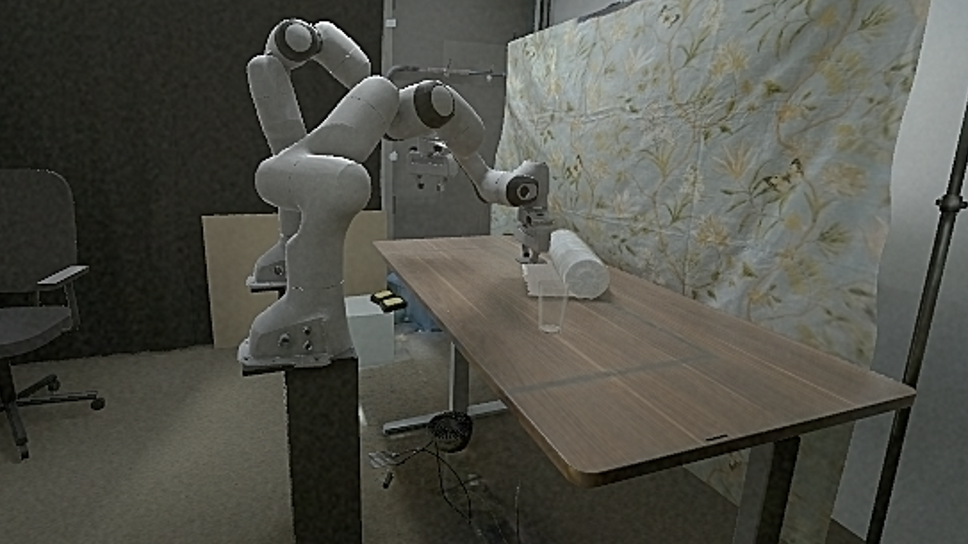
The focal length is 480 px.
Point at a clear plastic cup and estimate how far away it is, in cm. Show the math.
Pixel: (548, 300)
Edges: (554, 280), (554, 333)
Size in the image = 333 - 280 = 53 px
Physical size ~ 12.4 cm
Depth = focal length * physical size / size in the image = 480 * 12.4 / 53 = 112.3 cm
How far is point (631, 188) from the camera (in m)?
1.514
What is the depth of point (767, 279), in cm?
117.3
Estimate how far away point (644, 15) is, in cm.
146.9
